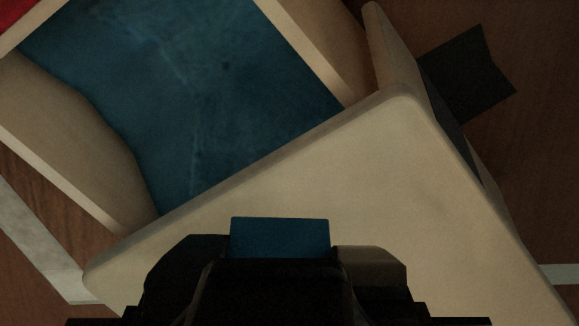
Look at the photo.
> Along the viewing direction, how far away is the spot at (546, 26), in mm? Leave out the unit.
313
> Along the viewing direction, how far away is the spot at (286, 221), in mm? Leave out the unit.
197
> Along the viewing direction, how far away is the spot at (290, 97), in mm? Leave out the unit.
267
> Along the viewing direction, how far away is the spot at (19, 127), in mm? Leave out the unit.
250
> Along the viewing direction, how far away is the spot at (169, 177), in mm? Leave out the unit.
291
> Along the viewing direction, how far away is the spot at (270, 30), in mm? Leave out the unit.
266
